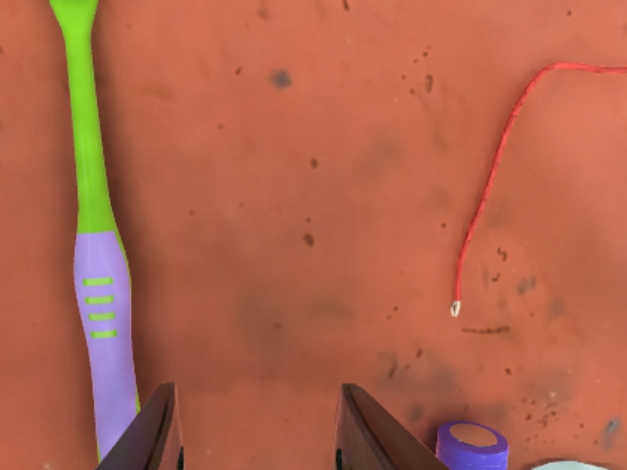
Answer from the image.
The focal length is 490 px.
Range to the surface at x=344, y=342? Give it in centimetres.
Maybe 14.2 cm.
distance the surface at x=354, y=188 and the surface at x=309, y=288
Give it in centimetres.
approx 2.9 cm
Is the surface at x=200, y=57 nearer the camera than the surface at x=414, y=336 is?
yes
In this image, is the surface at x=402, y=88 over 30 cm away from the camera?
no
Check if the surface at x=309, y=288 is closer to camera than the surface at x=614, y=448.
yes
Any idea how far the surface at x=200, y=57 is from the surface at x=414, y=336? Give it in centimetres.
The distance is about 9.6 cm.
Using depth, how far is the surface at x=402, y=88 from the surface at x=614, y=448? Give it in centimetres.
About 13.4 cm.
